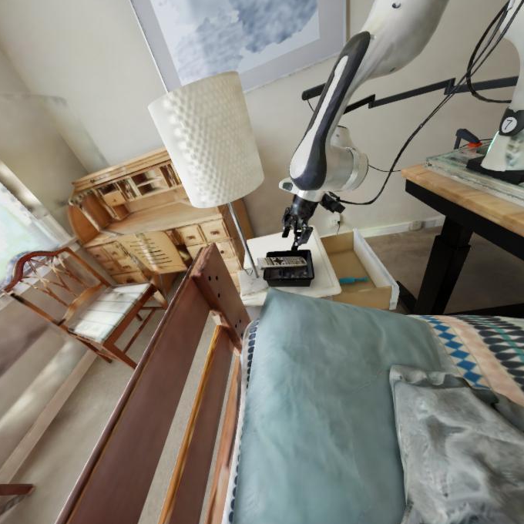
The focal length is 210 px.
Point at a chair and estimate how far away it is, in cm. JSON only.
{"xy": [106, 321], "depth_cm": 128.3}
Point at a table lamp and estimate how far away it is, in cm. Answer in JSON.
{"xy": [221, 162], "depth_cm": 44.7}
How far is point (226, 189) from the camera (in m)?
0.480
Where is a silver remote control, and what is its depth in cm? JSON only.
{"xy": [267, 265], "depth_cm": 73.0}
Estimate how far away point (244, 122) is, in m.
0.451
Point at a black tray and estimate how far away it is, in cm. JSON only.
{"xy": [302, 282], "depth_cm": 70.0}
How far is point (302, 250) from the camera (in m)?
0.805
